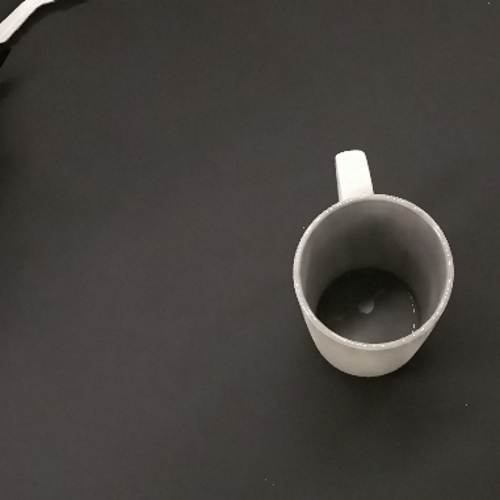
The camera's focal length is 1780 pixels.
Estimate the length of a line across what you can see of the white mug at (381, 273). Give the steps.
Real size ≈ 8.5 cm
Edge pixels: (300, 239), (447, 301)
Apparent size = √((447 − 300)² + (301 − 239)²) = 160 px
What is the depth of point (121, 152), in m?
1.100
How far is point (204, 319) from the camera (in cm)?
107.8
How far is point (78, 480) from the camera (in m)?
1.066
